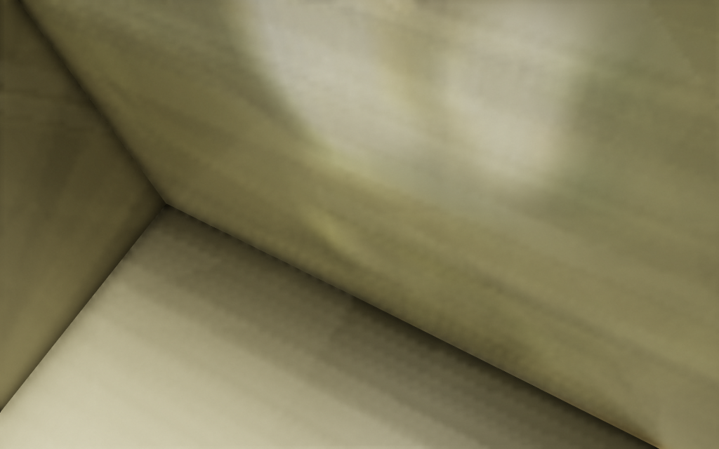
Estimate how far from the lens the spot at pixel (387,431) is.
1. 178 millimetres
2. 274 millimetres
2
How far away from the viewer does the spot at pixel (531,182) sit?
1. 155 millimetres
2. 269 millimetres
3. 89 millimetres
1
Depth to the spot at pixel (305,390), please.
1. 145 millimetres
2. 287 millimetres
2
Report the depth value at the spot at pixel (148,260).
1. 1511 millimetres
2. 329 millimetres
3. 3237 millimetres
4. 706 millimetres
2
